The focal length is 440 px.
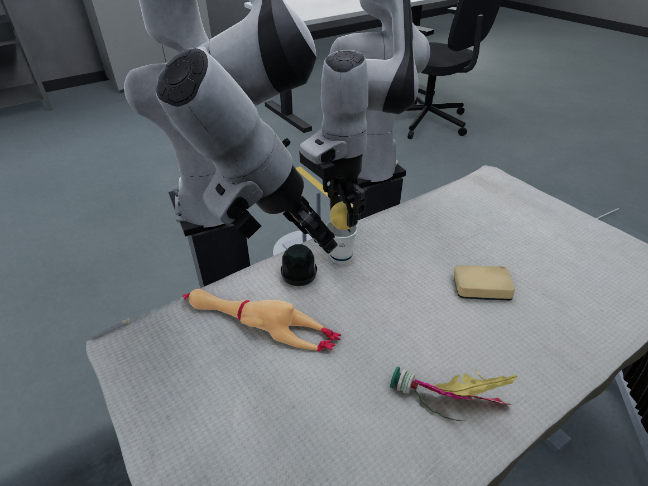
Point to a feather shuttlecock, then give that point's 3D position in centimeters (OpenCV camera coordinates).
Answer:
(407, 382), at (14.1, 23.7, 75.2)

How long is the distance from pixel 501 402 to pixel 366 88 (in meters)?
0.591

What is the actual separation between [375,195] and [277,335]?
0.627m

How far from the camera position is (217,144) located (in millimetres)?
496

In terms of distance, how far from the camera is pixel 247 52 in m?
0.517

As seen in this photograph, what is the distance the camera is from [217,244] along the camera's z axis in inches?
46.06

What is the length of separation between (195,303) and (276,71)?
1.790 ft

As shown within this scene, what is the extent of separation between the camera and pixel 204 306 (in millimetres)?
908

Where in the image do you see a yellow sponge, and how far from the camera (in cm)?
(486,278), 95.3 cm

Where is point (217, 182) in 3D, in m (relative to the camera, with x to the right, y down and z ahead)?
(-0.141, -0.080, 0.583)

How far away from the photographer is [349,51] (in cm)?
79.3

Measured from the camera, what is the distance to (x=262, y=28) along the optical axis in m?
0.508

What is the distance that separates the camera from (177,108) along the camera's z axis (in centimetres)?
46.2

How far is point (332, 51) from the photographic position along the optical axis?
1.111 meters

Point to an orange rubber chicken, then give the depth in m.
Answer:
[268, 317], 0.843 m

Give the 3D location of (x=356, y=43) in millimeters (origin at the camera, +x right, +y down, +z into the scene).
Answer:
(80, -486, 1086)

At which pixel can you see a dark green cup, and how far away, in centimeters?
(296, 265), 94.2 centimeters

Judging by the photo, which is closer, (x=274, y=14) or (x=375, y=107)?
(x=274, y=14)

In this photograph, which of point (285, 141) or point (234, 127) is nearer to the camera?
point (234, 127)

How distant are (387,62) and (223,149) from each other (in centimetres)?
47.8

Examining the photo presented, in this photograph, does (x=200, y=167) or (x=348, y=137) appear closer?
(x=348, y=137)
